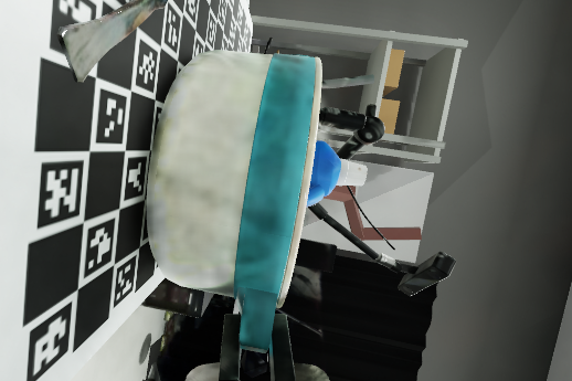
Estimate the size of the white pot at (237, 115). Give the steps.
Physical span ≈ 10.1 cm
Edges: (211, 292), (248, 53)
Apparent span = √((248 - 211)² + (292 - 53)²) = 242 px
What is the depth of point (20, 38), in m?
0.062
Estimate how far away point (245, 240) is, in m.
0.115
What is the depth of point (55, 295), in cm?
8.4
